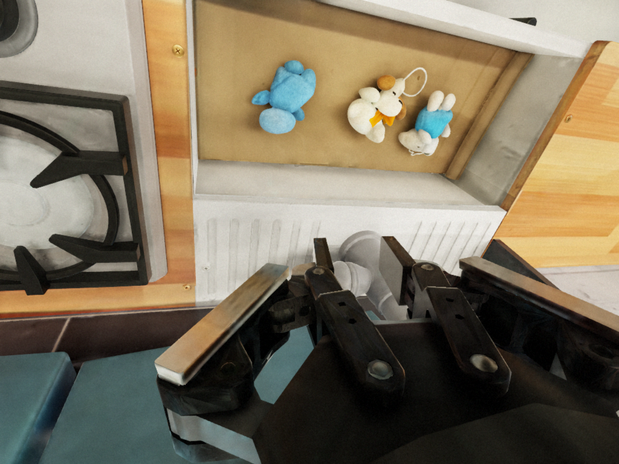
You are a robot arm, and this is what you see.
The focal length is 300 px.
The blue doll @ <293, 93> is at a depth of 273 millimetres.
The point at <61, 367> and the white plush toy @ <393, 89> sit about 350 millimetres from each other.
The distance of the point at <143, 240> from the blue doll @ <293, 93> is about 177 millimetres.
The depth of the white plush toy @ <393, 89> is 296 millimetres.
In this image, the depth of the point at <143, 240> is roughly 219 millimetres.
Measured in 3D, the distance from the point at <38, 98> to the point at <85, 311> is 189 millimetres.
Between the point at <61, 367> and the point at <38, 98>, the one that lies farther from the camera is the point at <61, 367>.
